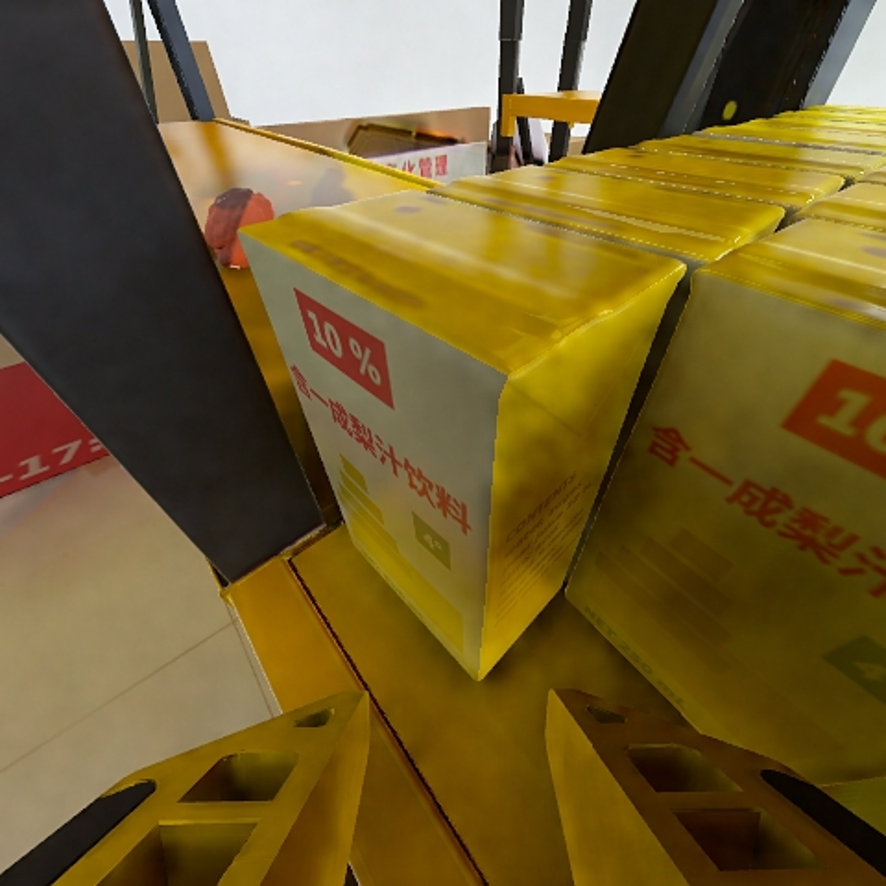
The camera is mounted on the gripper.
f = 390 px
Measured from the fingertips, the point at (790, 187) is 13 centimetres away.
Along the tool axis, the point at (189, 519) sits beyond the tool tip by 4 centimetres.
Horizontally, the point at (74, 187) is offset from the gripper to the left.
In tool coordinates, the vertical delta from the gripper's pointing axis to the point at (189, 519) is 3 centimetres up.
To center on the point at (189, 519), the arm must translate left.
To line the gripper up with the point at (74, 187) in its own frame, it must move 10 centimetres up.
